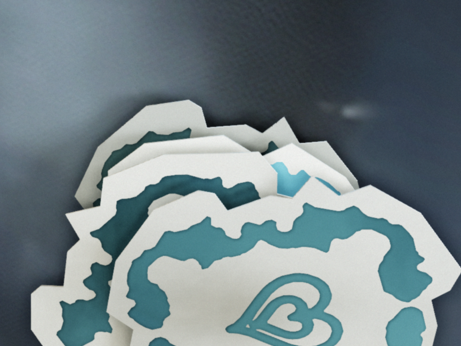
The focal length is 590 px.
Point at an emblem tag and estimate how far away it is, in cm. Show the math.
Pixel: (289, 325)
Edge pixels: (110, 314), (459, 275)
Apparent span = sqrt((459 - 110)**2 + (314 - 275)**2) = 351 px
Real span ~ 6.4 cm
Depth = focal length * real span / apparent span = 590 * 6.4 / 351 = 10.8 cm
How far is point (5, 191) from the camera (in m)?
0.11
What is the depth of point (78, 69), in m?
0.10
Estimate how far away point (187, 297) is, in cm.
10.7
